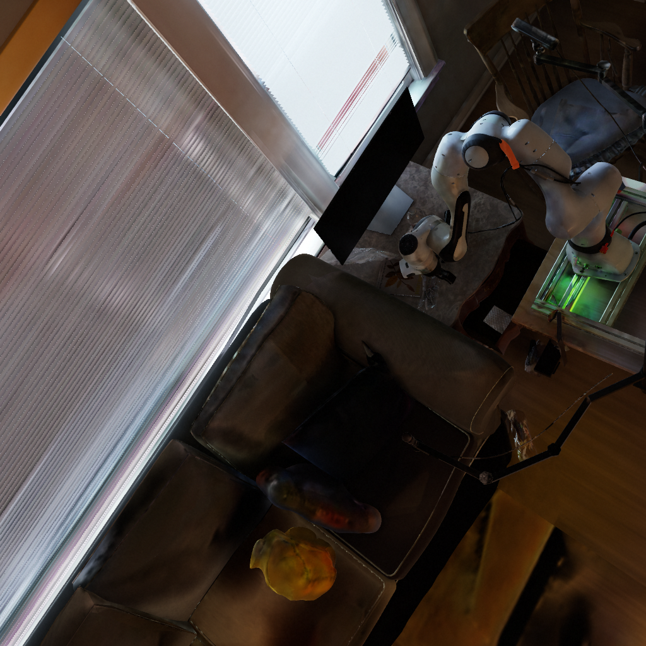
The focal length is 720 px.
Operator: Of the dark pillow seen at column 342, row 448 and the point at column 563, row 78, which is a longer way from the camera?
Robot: The point at column 563, row 78
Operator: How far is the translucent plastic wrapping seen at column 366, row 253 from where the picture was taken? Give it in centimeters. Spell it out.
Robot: Two hundred eighty-six centimetres
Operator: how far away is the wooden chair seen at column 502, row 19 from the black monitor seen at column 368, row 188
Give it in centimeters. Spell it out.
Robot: Eighty-two centimetres
